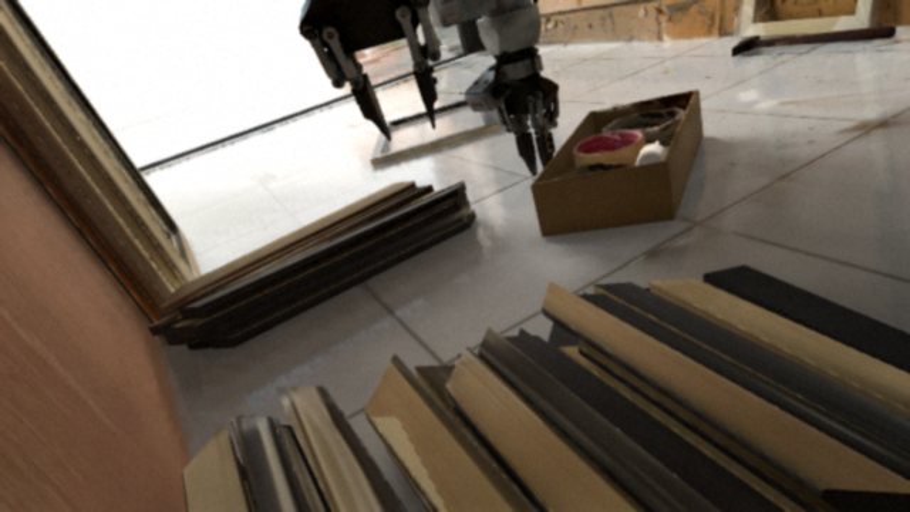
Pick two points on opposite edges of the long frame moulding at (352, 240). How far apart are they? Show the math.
True size ≈ 34.2 cm
Endpoints: (183, 317), (464, 191)
Size in the image = sqrt((464 - 183)^2 + (317 - 191)^2) = 308 px
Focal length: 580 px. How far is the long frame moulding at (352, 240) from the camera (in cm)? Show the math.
Depth = focal length * true size / size in the image = 580 * 34.2 / 308 = 64.4 cm
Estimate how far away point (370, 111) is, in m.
0.453
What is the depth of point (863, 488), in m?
0.230
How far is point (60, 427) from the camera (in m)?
0.265
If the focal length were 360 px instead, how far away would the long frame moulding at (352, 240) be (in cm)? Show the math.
Depth = focal length * true size / size in the image = 360 * 34.2 / 308 = 40.0 cm
